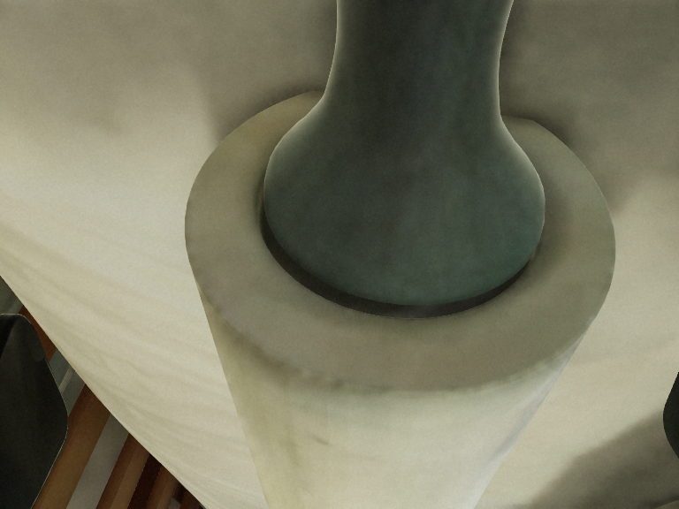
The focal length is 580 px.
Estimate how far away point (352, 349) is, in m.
0.069
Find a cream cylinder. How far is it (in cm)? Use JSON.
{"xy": [340, 325], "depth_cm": 7.1}
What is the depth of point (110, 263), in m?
0.178
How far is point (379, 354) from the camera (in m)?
0.069
